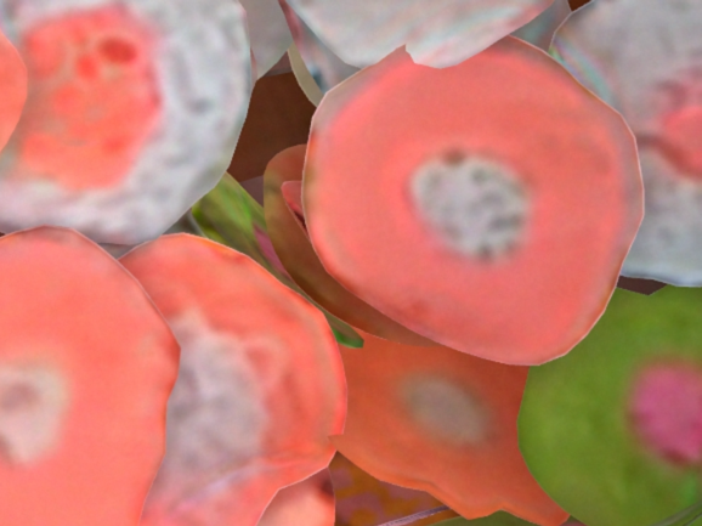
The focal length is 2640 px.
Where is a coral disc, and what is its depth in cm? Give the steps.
Location: (463, 156)
Opposite edges: (315, 109), (622, 262)
Size in pixels = √((622 - 315)² + (262 - 109)²) = 343 px
True size ≈ 7.1 cm
Depth = focal length · true size / size in pixels = 2640 · 7.1 / 343 = 54.6 cm
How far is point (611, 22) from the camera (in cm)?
55.5
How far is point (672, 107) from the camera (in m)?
0.552
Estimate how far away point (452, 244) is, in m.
0.541
